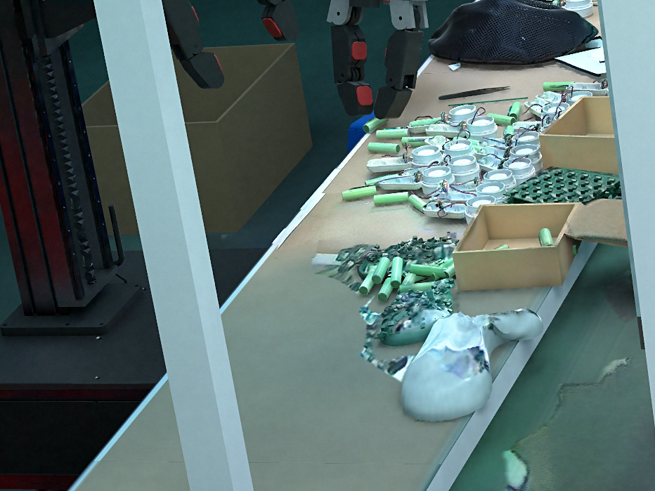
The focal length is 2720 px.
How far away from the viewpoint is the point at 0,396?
4219 millimetres

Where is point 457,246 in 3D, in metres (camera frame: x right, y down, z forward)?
(0.168, 0.001, 3.535)

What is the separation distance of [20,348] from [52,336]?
0.058 m

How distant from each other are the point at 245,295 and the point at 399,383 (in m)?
0.403

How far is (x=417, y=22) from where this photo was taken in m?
4.101

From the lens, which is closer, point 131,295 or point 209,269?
point 209,269

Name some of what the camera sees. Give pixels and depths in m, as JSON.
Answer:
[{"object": "fan", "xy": [397, 164], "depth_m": 3.959}, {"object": "cardboard box", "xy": [547, 264], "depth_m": 3.489}, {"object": "black mesh bag", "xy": [502, 40], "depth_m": 4.338}]

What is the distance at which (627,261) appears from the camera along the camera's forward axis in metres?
3.634

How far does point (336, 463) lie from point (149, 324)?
125.1cm

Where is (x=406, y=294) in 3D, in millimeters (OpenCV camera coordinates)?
(102, 63, 3502)

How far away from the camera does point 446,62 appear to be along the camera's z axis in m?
4.416

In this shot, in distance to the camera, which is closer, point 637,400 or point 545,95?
point 637,400

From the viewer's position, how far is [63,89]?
4.319 m

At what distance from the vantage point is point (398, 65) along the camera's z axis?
4.103 metres

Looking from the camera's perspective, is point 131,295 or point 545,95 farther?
point 131,295

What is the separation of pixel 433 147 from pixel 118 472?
0.968 metres

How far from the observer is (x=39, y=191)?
168.01 inches

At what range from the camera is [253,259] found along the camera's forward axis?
14.830 ft
